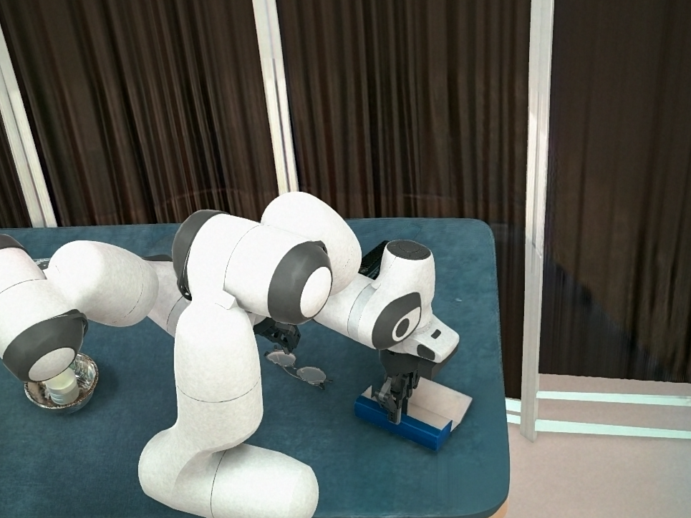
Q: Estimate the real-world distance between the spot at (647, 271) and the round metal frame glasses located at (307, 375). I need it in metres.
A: 0.82
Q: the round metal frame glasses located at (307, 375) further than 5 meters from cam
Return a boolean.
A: False
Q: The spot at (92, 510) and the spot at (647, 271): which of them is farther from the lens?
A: spot at (647, 271)
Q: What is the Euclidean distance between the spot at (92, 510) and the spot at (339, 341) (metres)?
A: 0.54
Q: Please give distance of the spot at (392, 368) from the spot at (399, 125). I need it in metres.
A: 0.68
